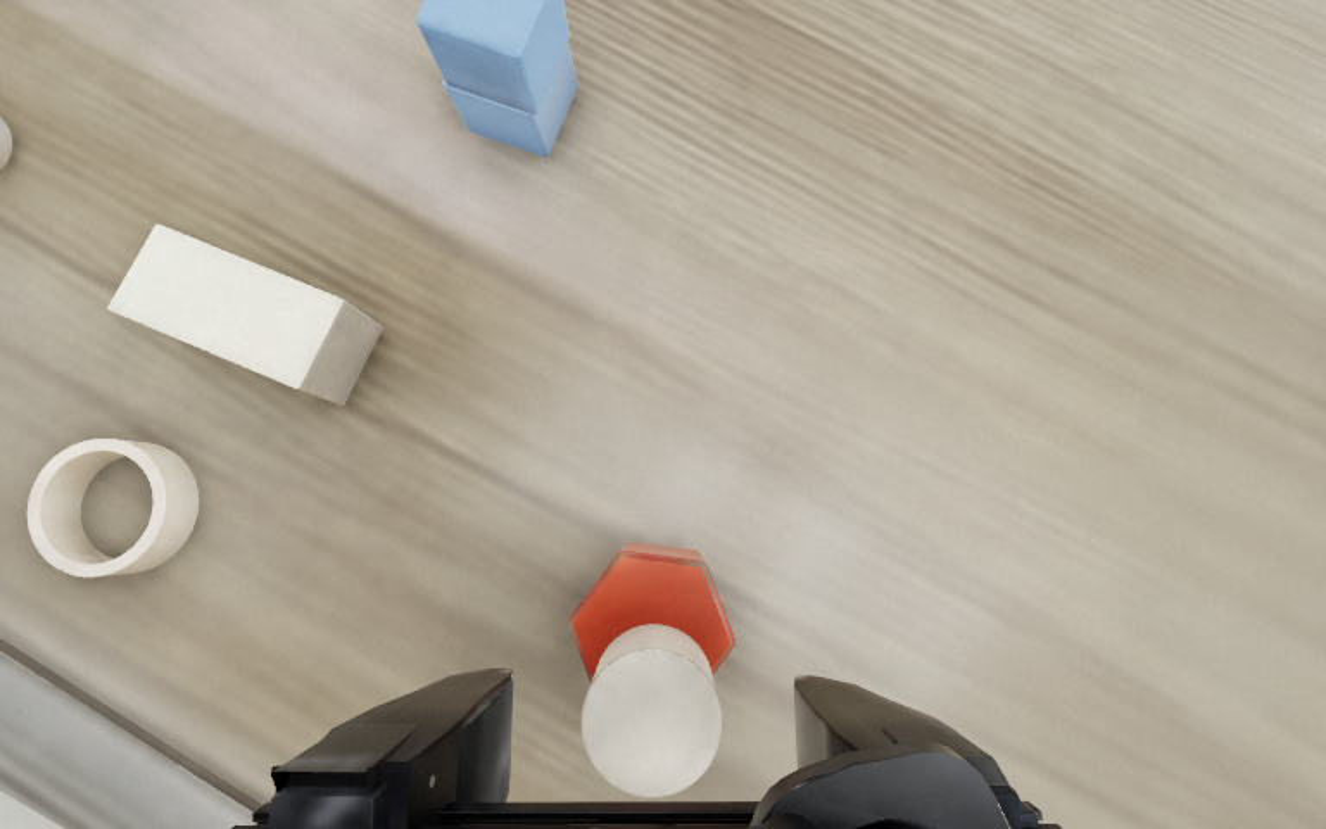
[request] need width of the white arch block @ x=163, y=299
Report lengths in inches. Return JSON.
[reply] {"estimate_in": 1.1}
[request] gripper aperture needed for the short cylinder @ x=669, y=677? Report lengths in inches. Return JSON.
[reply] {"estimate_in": 1.1}
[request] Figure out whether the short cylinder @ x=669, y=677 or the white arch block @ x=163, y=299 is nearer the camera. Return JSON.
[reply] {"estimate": "short cylinder"}
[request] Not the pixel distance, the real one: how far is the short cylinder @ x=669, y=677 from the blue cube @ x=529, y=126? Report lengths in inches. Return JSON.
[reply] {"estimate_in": 6.5}
